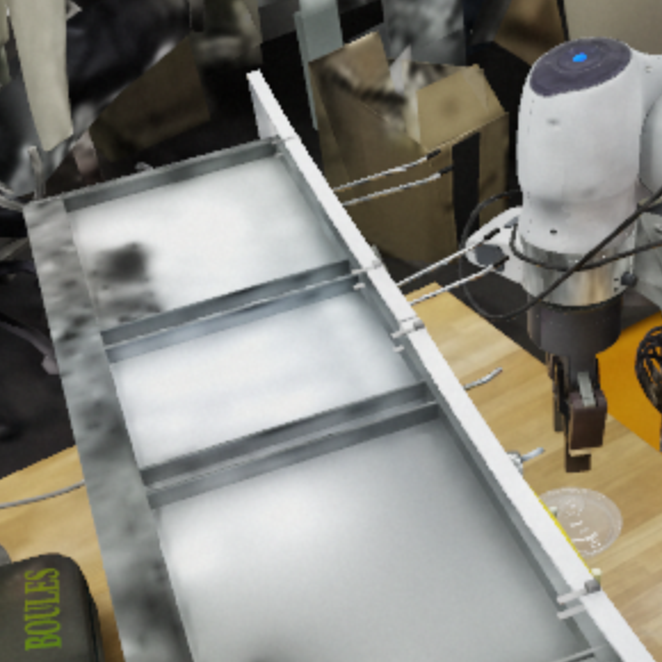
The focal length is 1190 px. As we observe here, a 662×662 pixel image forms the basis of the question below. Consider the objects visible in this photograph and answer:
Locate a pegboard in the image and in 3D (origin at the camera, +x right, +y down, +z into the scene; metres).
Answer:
(272, 370), at (-0.036, 0.025, 0.729)

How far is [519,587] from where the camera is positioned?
560 mm

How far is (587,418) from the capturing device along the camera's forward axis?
941 millimetres

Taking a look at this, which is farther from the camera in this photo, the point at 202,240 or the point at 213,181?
the point at 213,181

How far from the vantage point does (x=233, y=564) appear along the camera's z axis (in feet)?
1.967

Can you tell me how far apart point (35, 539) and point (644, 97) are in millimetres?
731

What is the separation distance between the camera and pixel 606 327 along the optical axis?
93.6cm

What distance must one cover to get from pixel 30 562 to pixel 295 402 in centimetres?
47.5

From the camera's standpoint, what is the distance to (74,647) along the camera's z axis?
0.975 meters

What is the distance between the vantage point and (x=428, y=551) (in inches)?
23.15

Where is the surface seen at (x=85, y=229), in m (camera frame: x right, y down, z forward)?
(-0.183, -0.074, 0.905)

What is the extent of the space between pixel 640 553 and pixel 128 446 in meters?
0.583

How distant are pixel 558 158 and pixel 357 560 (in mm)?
378

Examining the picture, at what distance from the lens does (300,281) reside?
79.6 centimetres

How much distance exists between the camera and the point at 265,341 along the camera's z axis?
0.756 m

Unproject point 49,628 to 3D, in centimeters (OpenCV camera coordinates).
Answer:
(-24.1, 25.4, 99.6)
